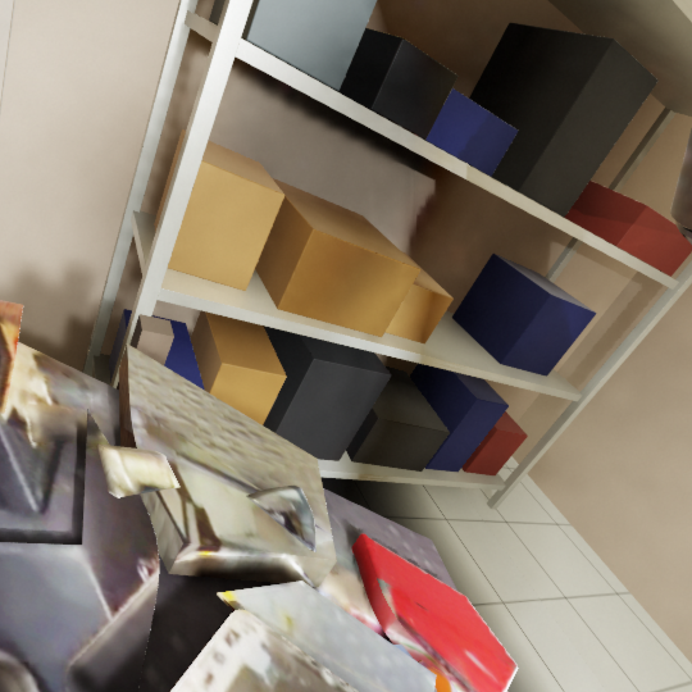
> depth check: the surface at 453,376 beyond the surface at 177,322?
Yes
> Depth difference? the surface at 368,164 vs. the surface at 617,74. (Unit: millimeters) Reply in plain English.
The surface at 368,164 is farther by 305 millimetres.
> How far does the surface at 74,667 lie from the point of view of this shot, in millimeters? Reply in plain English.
Estimated at 226 millimetres.
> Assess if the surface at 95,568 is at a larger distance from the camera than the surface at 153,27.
No
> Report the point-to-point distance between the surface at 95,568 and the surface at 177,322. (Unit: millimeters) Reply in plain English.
Roughly 1191 millimetres.
